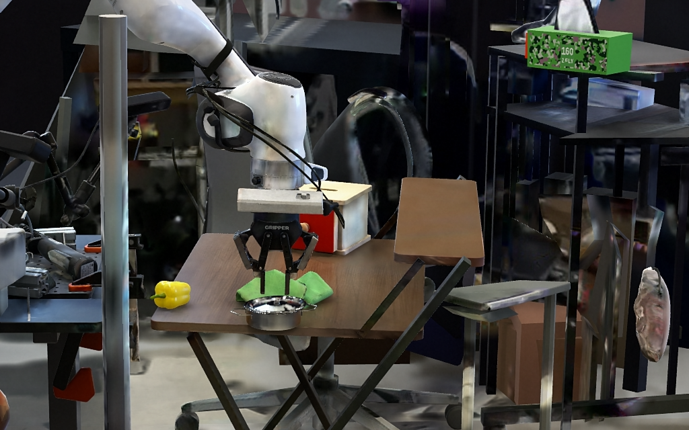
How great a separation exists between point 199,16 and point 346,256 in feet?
2.162

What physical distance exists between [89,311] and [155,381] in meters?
1.866

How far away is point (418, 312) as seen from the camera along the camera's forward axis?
2.610m

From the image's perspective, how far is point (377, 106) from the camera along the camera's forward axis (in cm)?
379.5

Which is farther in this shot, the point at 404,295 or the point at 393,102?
the point at 393,102

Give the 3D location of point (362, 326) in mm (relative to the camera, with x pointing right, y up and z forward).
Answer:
(29, -183, 2620)

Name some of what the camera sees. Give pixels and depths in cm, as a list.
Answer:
- yellow bell pepper [178,291]: 270.8 cm
- silver pot [269,320]: 259.6 cm

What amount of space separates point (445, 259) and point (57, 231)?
2.667 feet

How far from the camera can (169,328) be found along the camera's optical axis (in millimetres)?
2644

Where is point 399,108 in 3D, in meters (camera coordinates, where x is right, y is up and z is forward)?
(0.130, 0.252, 3.796)

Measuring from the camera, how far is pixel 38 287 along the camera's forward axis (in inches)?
107.17

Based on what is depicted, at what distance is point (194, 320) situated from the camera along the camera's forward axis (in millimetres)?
2655

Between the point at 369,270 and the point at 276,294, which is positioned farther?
the point at 369,270

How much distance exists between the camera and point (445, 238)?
271.4 cm

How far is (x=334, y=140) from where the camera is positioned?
12.623 ft

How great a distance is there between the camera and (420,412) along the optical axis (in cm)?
428.8

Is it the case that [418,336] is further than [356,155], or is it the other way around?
[356,155]

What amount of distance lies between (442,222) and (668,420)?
5.470 feet
